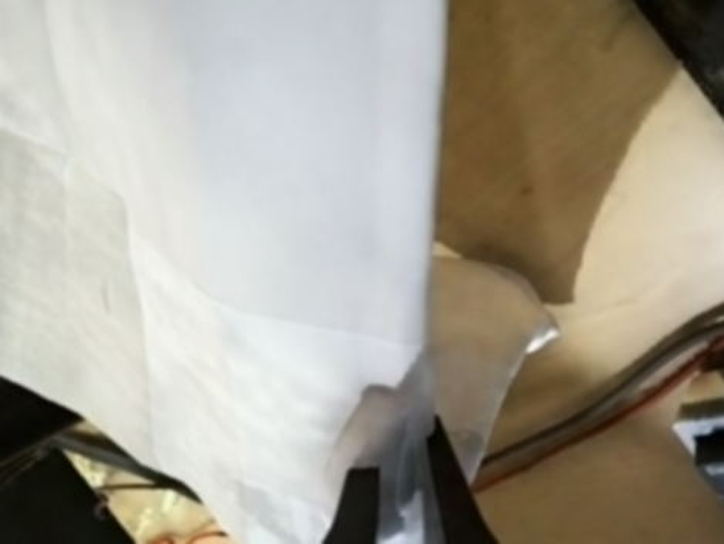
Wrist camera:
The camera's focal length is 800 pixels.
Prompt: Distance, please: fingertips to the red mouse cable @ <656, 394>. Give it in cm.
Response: 17.2 cm.

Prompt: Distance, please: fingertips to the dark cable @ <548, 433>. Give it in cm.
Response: 18.9 cm.

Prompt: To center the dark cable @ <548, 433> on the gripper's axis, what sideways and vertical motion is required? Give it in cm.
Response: Right by 6.8 cm; down by 11.0 cm.

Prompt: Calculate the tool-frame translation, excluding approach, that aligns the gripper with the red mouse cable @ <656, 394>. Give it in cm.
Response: Right by 10.0 cm; down by 7.6 cm.

